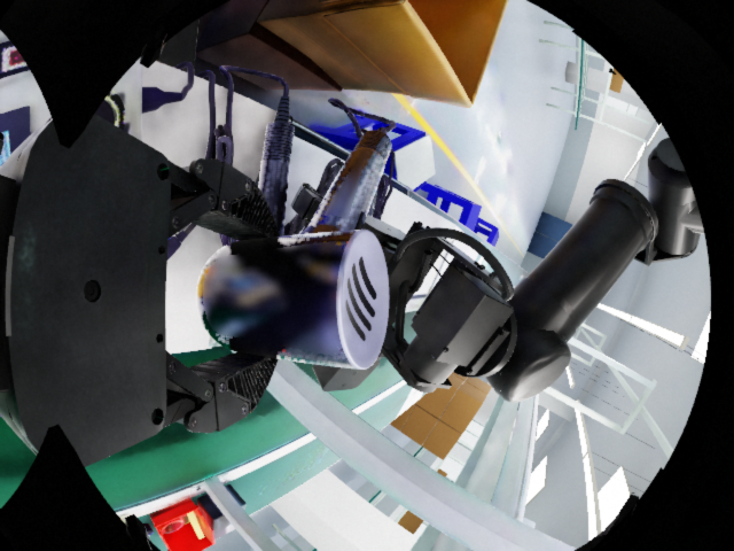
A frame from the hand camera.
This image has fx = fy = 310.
**Is it the dryer cord seen at 229,109 or the hair dryer seen at 303,274 that's closer to the camera? Answer in a sentence.**
In this photo, of the dryer cord seen at 229,109 and the hair dryer seen at 303,274, the one closer to the camera is the hair dryer.

**Is it the spot at 384,411 or the spot at 584,276 that's closer to the camera? Answer in a sentence.**
In this photo, of the spot at 384,411 and the spot at 584,276, the one closer to the camera is the spot at 584,276.

**Is it the spot at 120,475 or the spot at 270,14 that's closer to the camera? Answer in a sentence.**
In this photo, of the spot at 120,475 and the spot at 270,14, the one closer to the camera is the spot at 120,475.

**Is it the spot at 203,83 or the spot at 299,181 that's closer to the camera? Answer in a sentence.**
In this photo, of the spot at 203,83 and the spot at 299,181, the one closer to the camera is the spot at 203,83.

**What's the camera's distance to the spot at 356,270? I need it in inches. Answer in a sentence.**
Along the camera's viewing axis, the spot at 356,270 is 5.9 in out.

